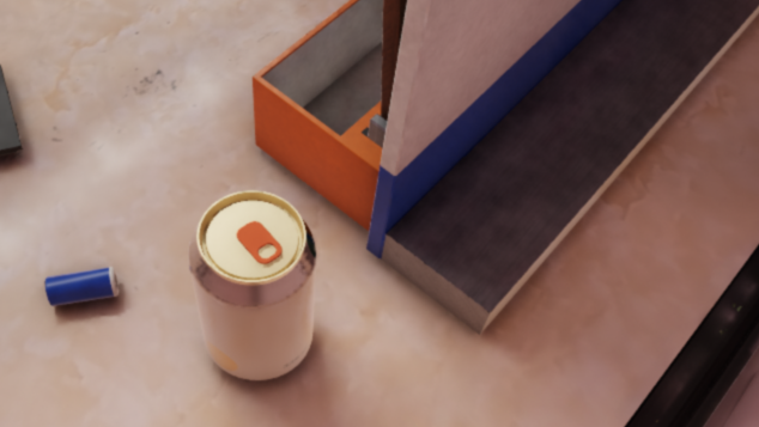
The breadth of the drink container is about 0.062 m.
